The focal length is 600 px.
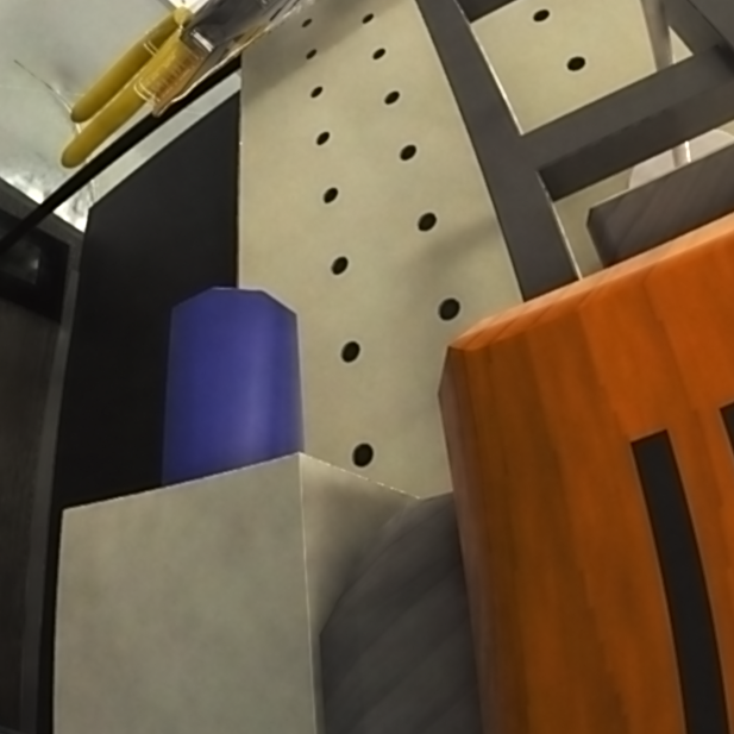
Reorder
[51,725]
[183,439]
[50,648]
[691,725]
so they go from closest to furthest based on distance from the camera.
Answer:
1. [691,725]
2. [183,439]
3. [51,725]
4. [50,648]

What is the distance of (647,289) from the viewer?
0.038 meters

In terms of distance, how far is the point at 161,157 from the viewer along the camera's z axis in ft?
1.474

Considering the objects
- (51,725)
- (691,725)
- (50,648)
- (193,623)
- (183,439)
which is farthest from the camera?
(50,648)

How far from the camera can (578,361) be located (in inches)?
1.53

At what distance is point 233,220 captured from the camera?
365 millimetres

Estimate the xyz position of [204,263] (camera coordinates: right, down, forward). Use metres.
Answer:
(-0.103, -0.065, 0.367)

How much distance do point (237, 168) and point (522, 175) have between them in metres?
0.345

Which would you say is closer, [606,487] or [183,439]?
[606,487]

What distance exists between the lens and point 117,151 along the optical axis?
32.0 centimetres

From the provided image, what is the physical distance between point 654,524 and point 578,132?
0.055 m

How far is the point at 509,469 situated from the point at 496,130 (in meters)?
0.056

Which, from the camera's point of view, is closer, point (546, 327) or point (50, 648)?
point (546, 327)

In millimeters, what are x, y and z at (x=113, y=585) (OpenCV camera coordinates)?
(-29, 27, 65)

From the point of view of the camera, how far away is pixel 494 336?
4.4cm

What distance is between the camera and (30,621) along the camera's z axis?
1.067 feet

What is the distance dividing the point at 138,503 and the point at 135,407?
0.311 m

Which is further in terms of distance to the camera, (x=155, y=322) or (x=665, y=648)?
(x=155, y=322)

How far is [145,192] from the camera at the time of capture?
1.453ft

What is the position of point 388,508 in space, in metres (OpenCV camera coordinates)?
(0.003, 0.017, 0.071)

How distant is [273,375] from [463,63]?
5.6 cm

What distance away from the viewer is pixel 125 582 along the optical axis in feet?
0.210
